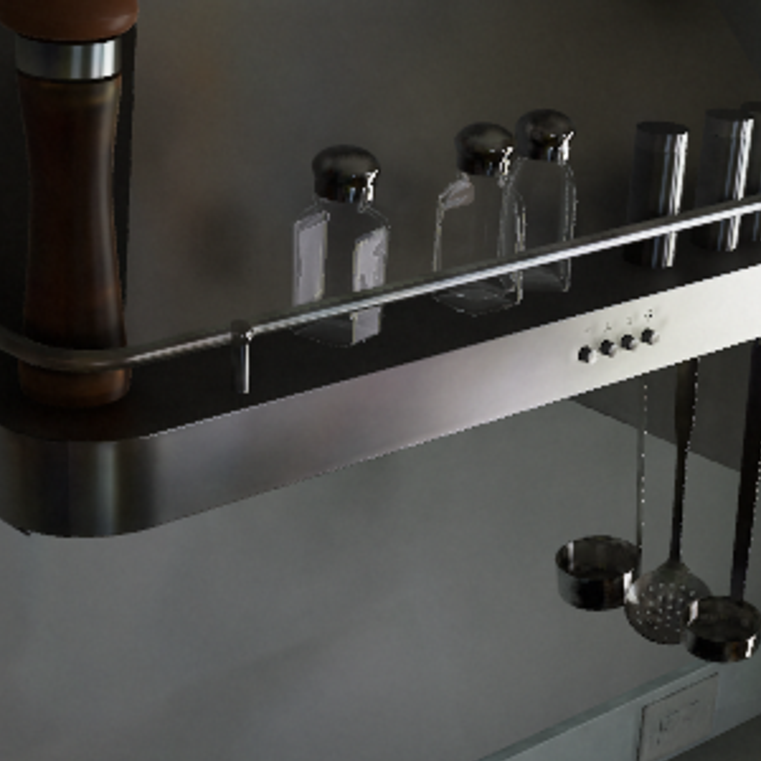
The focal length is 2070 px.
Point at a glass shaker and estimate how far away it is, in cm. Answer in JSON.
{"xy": [358, 252], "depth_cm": 106.2}
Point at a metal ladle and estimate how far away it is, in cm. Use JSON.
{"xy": [708, 625], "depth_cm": 171.5}
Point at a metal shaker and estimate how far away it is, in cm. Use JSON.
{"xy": [668, 158], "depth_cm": 120.9}
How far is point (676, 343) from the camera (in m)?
1.235
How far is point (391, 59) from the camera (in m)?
1.181
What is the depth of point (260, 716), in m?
1.816
